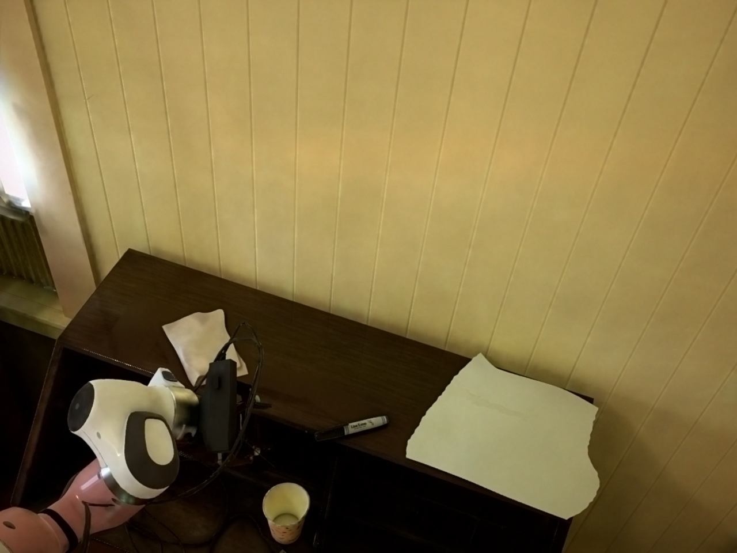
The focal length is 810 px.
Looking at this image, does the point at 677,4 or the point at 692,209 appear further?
the point at 692,209

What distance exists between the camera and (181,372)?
1.514m

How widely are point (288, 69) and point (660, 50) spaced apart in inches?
22.09

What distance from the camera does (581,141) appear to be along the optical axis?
47.52 inches

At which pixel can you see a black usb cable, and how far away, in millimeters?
(275, 547), 1558 millimeters

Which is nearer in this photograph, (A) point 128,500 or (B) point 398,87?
(A) point 128,500

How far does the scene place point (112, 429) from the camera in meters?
1.081

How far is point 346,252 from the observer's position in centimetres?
154.1

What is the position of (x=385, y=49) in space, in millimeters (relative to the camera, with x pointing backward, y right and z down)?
(-1207, 25, -339)

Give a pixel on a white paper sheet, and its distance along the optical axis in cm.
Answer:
(520, 457), 145.5 cm

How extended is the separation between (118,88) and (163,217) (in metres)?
0.299

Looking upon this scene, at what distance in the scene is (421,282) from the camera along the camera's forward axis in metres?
1.532

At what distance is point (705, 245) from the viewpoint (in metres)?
1.263

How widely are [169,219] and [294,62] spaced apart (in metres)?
0.518

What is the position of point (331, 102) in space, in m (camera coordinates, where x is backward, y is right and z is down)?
(-1.307, -0.059, -0.281)

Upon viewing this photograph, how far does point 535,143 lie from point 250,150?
1.669ft

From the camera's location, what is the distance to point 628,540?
1.917 metres

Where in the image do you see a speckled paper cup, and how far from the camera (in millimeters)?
(284, 512), 1604 millimeters

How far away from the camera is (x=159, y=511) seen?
1.595m

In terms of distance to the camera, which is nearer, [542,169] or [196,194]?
[542,169]
